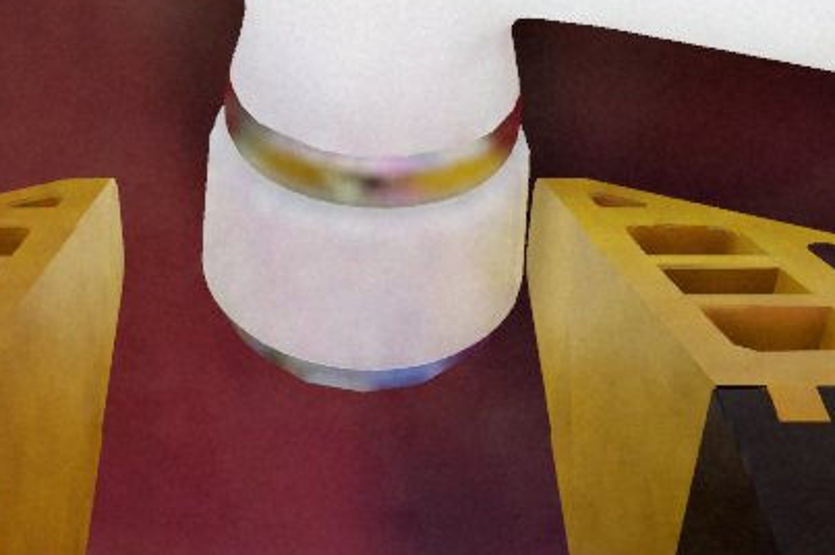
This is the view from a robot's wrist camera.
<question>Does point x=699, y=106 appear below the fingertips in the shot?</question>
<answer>No</answer>
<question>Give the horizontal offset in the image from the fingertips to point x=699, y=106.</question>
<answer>Right: 4.4 cm</answer>
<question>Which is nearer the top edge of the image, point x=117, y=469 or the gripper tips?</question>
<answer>The gripper tips</answer>
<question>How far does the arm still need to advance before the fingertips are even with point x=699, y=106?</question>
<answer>0.7 cm</answer>
